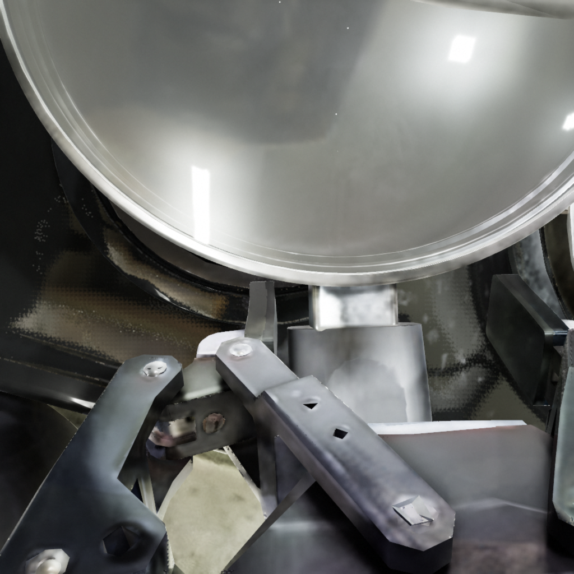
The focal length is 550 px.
Operator: Should the arm shift up or down, in the image from its camera, to be aimed at the spot at pixel (x=25, y=171)?
Robot: Go up to aim at the spot at pixel (x=25, y=171).
Operator: What's the left-right and up-down distance between where the gripper is pointing and the spot at pixel (x=72, y=205)?
Robot: 12.0cm left and 0.8cm up should do it.
Operator: Please report the left/right offset of the spot at pixel (x=132, y=282) from the gripper.
Robot: Roughly 9.5cm left.
Operator: Is the spot at pixel (x=25, y=171) on the left or right of the gripper as seen in the photo?
Robot: The spot at pixel (x=25, y=171)? left.
Operator: In the approach direction, what's the distance between the fingertips and the spot at pixel (x=72, y=205)?
Robot: 7.7cm.
Operator: How far must I push the gripper forward so the fingertips line up with the spot at pixel (x=25, y=171)?
Robot: 8.7cm in the pointing direction.
